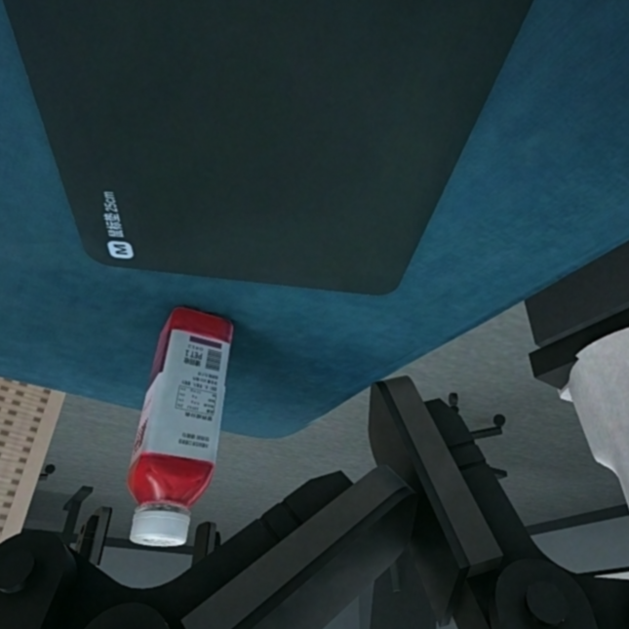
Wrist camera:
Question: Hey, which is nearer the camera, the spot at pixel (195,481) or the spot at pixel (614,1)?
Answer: The spot at pixel (614,1)

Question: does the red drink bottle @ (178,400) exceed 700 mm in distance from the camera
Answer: No

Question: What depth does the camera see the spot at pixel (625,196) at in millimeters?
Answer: 338 mm

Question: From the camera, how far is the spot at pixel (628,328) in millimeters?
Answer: 434 mm

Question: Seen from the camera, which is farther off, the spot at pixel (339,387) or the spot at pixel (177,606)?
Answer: The spot at pixel (339,387)

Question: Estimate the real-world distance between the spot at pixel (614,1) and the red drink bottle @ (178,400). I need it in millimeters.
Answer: 375 mm

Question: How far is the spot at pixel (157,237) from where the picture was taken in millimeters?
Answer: 382 mm

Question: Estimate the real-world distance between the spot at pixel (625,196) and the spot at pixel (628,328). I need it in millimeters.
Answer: 147 mm

